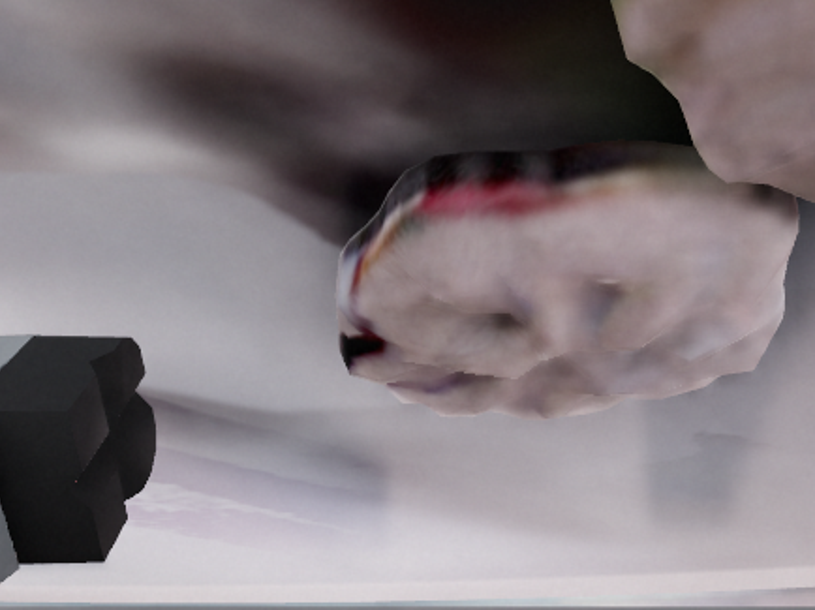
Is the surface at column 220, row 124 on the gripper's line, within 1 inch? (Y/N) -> N
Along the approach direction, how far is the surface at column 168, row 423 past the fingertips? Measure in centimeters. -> Roughly 8.8 centimeters
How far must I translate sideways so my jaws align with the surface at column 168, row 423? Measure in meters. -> Left by 0.074 meters
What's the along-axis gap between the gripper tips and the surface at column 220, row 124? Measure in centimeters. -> Roughly 2.4 centimeters
